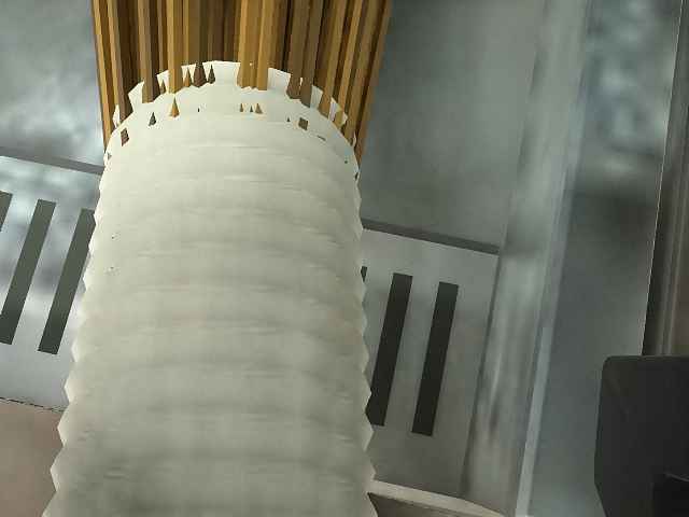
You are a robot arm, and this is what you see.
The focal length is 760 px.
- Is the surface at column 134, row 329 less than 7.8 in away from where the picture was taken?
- yes
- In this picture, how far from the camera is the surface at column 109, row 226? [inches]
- 4.5 in
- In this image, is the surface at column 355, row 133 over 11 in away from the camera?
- no
